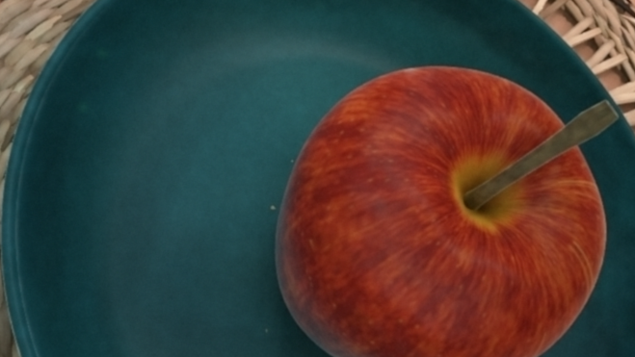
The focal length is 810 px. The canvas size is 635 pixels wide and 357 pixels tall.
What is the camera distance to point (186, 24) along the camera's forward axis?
24.5cm

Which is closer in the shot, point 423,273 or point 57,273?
point 423,273

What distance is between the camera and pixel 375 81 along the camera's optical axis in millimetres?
186

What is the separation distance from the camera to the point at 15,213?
18.3 cm

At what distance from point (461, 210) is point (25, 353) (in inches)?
3.83

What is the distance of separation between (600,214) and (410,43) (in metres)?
0.12

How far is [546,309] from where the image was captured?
0.17 meters

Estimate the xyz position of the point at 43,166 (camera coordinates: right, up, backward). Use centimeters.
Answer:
(-7.0, 0.3, -20.7)

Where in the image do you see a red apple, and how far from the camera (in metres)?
[436,258], 0.162 metres

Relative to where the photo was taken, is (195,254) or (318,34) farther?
(318,34)

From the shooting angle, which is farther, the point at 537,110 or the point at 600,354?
the point at 600,354

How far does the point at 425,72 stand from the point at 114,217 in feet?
0.32

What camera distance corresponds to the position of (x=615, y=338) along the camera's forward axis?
10.00 inches

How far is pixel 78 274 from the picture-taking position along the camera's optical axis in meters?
0.21

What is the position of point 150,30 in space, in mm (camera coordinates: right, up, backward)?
(-49, 43, -236)

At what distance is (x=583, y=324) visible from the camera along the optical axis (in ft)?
0.85

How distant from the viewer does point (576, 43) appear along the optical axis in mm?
323

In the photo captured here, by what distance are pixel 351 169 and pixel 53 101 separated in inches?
3.36
